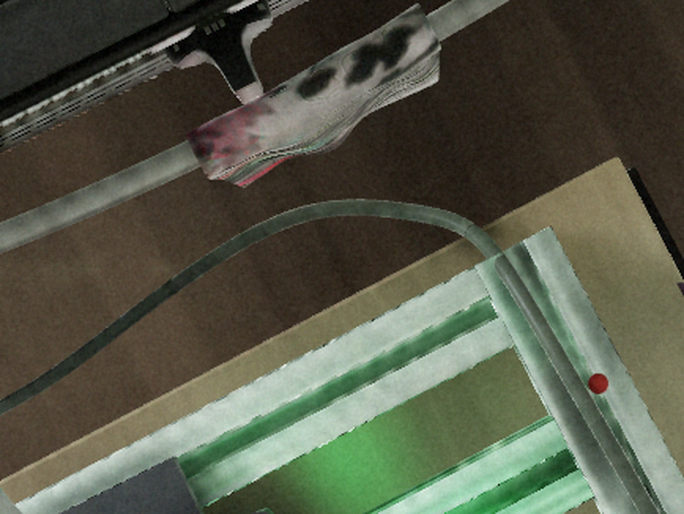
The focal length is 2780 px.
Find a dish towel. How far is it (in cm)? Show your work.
Pixel: (355, 90)
Endpoints: (204, 172), (438, 41)
Size in pixels = √((438 − 204)² + (172 − 41)²) = 268 px
True size ≈ 12.6 cm
Distance = focal length × true size ÷ size in pixels = 2780 × 12.6 ÷ 268 = 130.7 cm
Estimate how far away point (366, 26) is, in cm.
169.7
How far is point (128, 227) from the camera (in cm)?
207.8
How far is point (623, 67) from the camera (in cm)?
209.7
